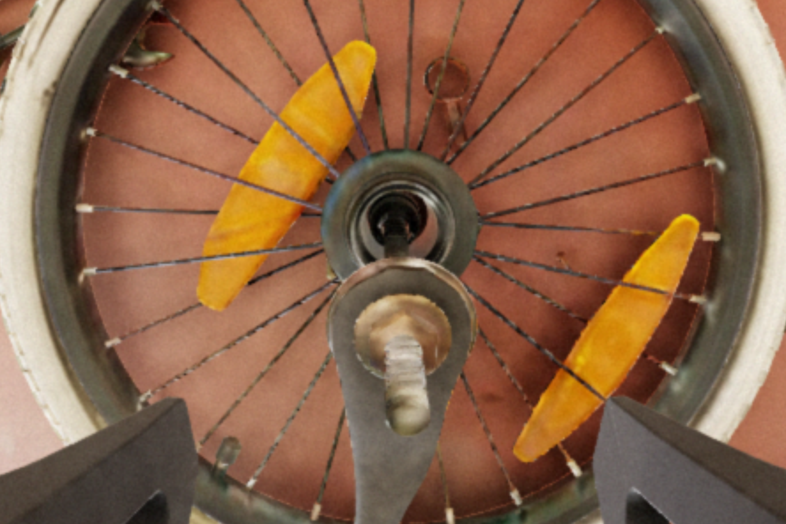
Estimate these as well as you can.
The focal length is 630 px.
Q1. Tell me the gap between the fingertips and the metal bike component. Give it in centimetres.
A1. Roughly 4.6 centimeters

